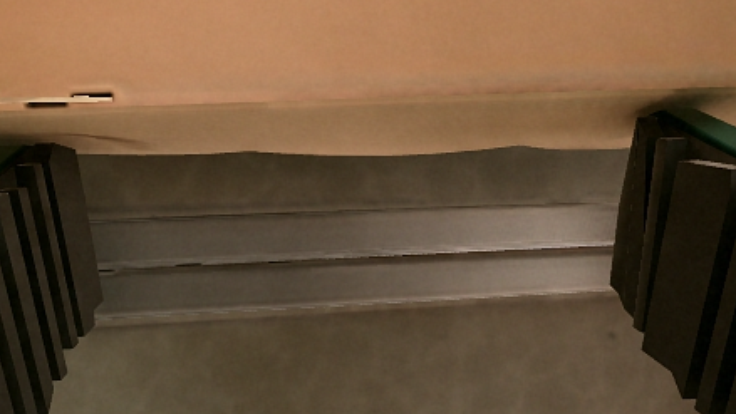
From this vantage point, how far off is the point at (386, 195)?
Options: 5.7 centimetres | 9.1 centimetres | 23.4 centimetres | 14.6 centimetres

14.6 centimetres

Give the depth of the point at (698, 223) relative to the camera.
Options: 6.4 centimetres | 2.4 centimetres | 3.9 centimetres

6.4 centimetres

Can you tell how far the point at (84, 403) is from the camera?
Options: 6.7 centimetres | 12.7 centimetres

12.7 centimetres

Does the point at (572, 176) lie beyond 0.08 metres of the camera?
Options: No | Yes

Yes

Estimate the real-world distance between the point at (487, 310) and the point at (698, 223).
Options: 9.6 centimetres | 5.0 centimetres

9.6 centimetres

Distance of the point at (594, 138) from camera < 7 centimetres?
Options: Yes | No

No

